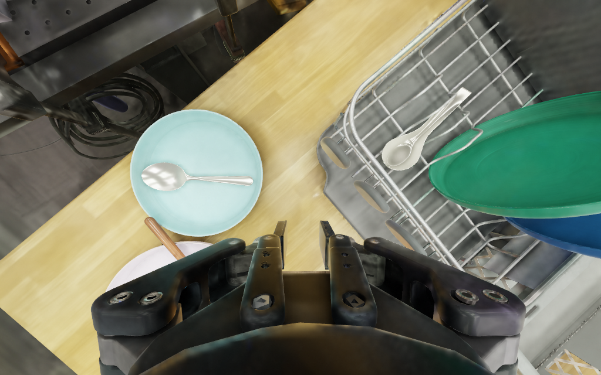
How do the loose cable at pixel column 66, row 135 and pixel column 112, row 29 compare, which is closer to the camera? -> Pixel column 112, row 29
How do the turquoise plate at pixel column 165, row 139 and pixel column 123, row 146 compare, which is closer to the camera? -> The turquoise plate at pixel column 165, row 139
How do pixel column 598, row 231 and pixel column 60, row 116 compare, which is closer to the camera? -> Pixel column 598, row 231
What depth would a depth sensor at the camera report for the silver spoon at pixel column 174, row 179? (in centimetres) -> About 28.9 cm
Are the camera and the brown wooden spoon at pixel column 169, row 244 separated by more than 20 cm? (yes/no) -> Yes
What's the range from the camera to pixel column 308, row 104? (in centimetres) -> About 30.5 cm
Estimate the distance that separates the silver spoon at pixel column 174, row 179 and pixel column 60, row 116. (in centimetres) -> About 14.7 cm
